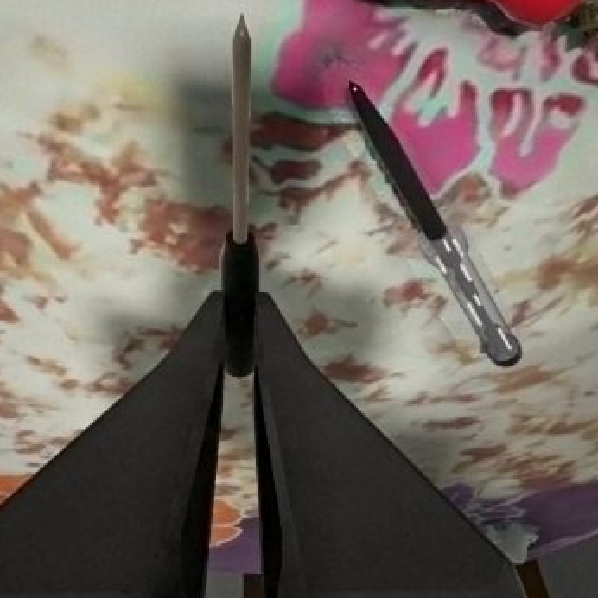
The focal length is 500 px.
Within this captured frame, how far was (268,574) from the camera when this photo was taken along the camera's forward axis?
0.297ft

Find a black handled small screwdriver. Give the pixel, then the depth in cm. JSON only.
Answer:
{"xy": [234, 279], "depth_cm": 10.4}

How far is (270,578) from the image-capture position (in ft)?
0.297

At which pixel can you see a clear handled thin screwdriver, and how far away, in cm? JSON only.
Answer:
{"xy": [476, 301], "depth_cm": 16.4}

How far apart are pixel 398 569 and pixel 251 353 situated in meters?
0.084

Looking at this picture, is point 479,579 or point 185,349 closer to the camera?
point 479,579

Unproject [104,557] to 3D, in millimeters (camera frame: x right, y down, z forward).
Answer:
(-17, 22, 44)

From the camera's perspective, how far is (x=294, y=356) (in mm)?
82

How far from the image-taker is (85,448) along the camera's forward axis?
0.057m

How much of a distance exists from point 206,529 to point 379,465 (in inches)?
1.91

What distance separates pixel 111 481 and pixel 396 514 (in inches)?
1.16

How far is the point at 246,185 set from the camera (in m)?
0.089

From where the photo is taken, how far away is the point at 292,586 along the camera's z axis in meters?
0.052

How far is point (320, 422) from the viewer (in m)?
0.066

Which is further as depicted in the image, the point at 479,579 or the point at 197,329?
the point at 197,329

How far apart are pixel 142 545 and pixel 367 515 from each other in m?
0.021

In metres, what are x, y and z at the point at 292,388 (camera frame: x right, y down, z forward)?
(-0.001, 0.012, 0.073)

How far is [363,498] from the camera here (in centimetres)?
5.4
